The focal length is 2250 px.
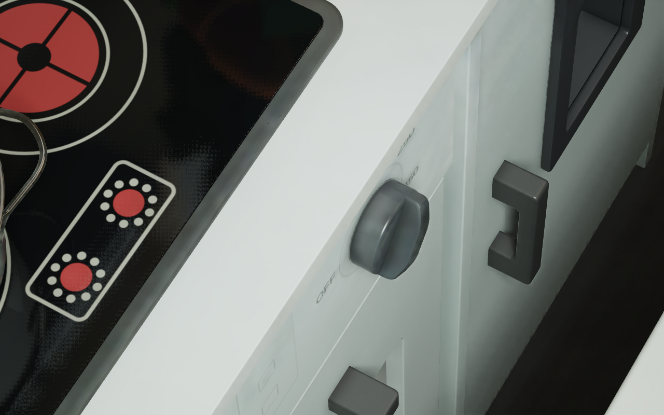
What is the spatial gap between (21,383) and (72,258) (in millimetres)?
54

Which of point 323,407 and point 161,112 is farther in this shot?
point 323,407

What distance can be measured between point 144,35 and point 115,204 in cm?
7.8

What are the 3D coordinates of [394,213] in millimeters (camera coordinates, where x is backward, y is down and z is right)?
(-920, 2, 26)

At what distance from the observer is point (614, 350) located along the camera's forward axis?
144.5 cm

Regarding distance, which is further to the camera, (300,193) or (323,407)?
(323,407)

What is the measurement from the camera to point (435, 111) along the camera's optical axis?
0.95m

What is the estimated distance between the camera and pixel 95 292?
849mm

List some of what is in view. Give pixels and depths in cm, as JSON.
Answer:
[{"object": "silver pot", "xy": [42, 143], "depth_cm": 83.5}, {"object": "oven knob", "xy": [396, 226], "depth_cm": 92.9}]

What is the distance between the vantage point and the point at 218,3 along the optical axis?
0.91 metres

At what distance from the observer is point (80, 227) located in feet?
2.83

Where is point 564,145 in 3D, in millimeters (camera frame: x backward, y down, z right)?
(-1191, -33, 123)

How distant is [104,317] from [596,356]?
0.65 m

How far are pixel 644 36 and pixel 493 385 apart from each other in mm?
230

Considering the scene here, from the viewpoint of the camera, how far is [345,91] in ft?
2.93

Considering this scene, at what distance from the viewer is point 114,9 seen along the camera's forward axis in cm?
91.1

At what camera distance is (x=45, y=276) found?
2.798 feet

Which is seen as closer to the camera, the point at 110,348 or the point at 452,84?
the point at 110,348
